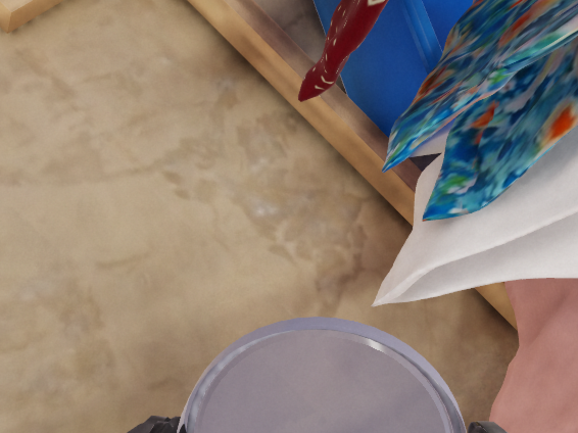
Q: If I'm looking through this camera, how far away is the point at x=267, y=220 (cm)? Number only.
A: 47.0
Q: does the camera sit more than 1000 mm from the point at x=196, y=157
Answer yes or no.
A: no
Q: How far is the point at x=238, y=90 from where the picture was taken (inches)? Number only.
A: 19.6
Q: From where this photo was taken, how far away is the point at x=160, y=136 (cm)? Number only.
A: 45.1
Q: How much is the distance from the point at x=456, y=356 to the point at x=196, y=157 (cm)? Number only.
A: 25.9
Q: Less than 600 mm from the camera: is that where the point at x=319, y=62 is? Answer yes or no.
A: yes
